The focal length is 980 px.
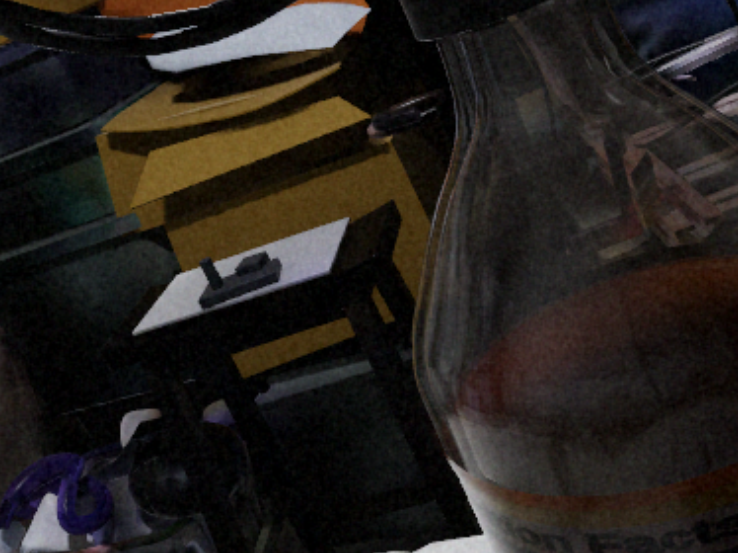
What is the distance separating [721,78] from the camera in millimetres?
980

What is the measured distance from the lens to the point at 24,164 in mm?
1867

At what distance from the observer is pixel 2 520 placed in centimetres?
182.6

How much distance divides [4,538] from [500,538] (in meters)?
1.904

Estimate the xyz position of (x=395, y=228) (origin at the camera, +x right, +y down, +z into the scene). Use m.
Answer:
(0.040, -0.073, 1.464)

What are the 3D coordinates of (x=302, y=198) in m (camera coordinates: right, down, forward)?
(-0.116, -0.137, 1.703)

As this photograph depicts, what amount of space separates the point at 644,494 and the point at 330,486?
178.3 cm

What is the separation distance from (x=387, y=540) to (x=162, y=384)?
69.0cm

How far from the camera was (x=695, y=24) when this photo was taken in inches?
37.58

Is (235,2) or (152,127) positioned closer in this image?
(235,2)

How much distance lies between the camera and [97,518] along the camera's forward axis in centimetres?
181.4

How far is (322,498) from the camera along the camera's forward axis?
188.7 centimetres

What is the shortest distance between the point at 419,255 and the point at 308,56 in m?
0.433

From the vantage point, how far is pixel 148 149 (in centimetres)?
179.6

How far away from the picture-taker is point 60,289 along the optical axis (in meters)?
2.002

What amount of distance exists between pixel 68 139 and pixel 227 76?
327mm

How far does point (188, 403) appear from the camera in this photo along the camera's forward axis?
1480mm

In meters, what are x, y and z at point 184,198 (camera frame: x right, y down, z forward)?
(-0.346, -0.147, 1.825)

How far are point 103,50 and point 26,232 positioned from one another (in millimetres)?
1808
